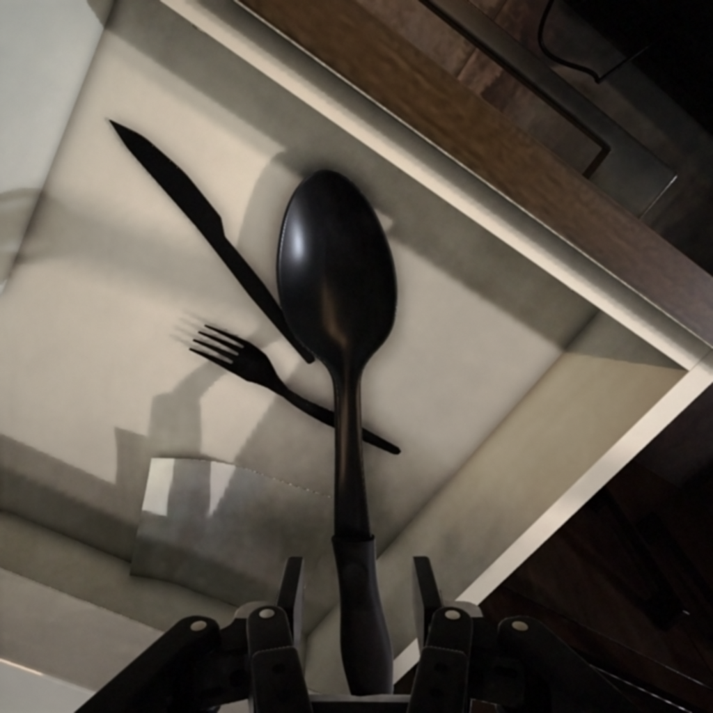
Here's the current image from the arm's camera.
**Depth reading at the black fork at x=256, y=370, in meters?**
Roughly 0.323 metres.

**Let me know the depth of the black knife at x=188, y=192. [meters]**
Depth: 0.278 metres.

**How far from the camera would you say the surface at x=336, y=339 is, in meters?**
0.300 metres.

